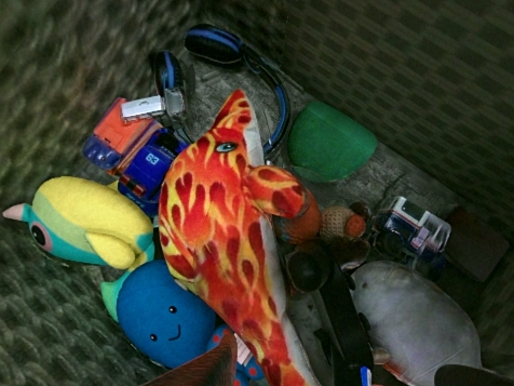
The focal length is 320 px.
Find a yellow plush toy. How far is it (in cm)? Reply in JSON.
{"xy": [70, 225], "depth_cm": 29.3}
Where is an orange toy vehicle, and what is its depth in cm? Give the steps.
Pixel: (117, 132)
Edge pixels: (91, 162), (175, 87)
Span in pixels = √((175 - 91)² + (162 - 87)²) = 113 px
Physical span ≈ 11.3 cm
Distance = focal length × physical span / span in pixels = 320 × 11.3 / 113 = 32.0 cm
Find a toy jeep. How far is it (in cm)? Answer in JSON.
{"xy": [433, 233], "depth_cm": 33.3}
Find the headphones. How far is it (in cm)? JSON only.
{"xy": [207, 41], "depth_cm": 35.4}
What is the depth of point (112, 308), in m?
0.30
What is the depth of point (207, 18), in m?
0.40
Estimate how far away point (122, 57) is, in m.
0.33
